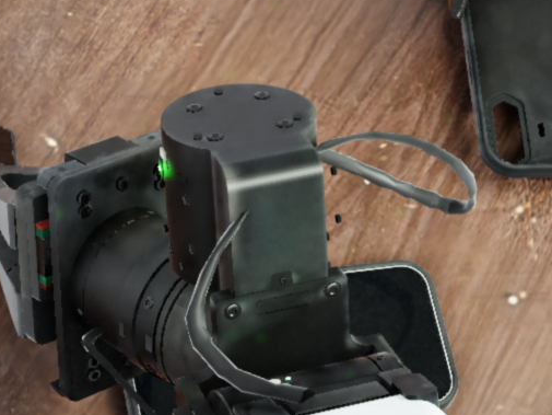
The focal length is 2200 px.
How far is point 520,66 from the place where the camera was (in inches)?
42.48

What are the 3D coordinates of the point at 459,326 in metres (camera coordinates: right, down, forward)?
(0.086, 0.056, 1.031)

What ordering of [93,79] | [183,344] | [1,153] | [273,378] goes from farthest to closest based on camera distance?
[93,79] → [1,153] → [183,344] → [273,378]

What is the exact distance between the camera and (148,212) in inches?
34.94

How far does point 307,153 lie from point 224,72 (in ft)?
1.018

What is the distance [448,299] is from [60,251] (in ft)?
0.772

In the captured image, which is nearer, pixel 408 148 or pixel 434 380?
pixel 434 380

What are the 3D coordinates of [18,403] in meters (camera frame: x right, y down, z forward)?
(-0.115, 0.087, 0.978)

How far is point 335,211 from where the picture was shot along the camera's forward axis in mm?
1049

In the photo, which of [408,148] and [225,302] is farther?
[408,148]

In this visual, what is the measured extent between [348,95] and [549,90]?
0.323 feet

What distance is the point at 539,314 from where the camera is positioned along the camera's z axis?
3.414 feet

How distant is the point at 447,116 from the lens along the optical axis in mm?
1085

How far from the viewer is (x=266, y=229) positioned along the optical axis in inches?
30.45

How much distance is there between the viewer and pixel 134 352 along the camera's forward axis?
0.857 metres

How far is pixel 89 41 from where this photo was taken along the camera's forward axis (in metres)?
1.073

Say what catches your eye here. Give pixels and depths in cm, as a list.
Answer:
- black slab (447, 402): 99.8 cm

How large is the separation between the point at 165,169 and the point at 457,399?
26.7cm
